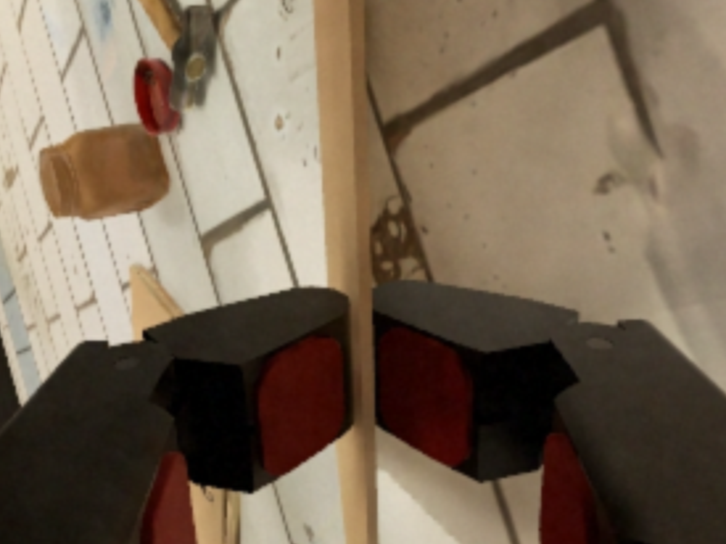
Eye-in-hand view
Compare the tan board @ x=357, y=175 with pixel x=421, y=437: which one is closer to the camera?

the tan board @ x=357, y=175

Tell me the distance from the viewpoint to the orange-brown jar @ x=135, y=170. Answer in centimeters.

54.1 cm

Work out which of pixel x=304, y=72 and pixel x=180, y=133 is closer to the camera.

pixel x=304, y=72

how far the red jar lid @ x=151, y=112 from the tan board @ x=357, y=175
Answer in centimeters.

46.7 cm

Is the red jar lid @ x=151, y=112 set back farther from the camera than pixel x=69, y=104?

no

distance from camera to pixel x=653, y=114? Answer in centimeters.

22.6 cm

Depth of pixel x=265, y=273 minus depth of pixel x=286, y=450? Answer in centimeters.

30.1 cm

Say how far the orange-brown jar @ x=135, y=170 is from pixel x=180, y=133. Answer in centimeters.

5.3 cm

